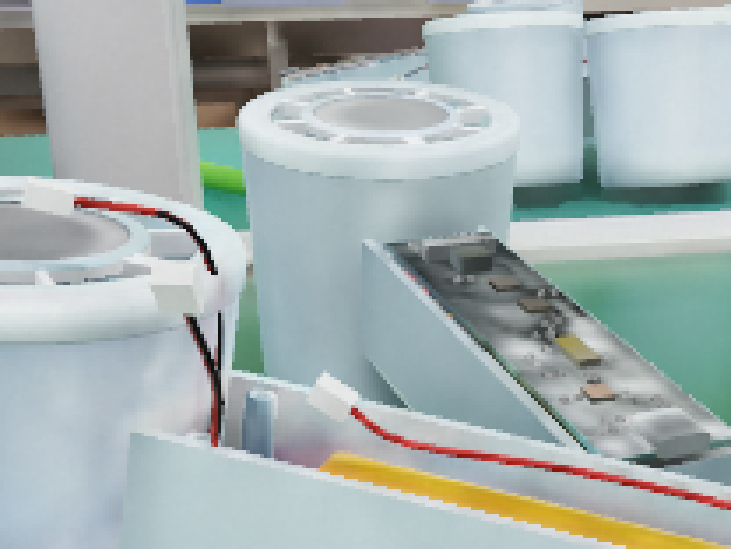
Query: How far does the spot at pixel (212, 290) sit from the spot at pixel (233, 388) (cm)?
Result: 2.2 cm
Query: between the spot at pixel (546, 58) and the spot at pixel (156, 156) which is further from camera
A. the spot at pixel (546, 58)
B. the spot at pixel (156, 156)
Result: A. the spot at pixel (546, 58)
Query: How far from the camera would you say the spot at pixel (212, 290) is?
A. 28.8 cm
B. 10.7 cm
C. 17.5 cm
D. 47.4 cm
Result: C. 17.5 cm
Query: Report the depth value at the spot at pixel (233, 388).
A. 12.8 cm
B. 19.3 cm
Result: B. 19.3 cm
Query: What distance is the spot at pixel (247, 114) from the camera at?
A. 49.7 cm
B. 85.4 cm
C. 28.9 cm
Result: C. 28.9 cm
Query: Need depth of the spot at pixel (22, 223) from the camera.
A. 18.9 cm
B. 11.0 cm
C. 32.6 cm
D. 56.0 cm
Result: A. 18.9 cm
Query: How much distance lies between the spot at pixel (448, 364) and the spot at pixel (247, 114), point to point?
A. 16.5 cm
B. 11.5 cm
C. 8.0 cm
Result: C. 8.0 cm
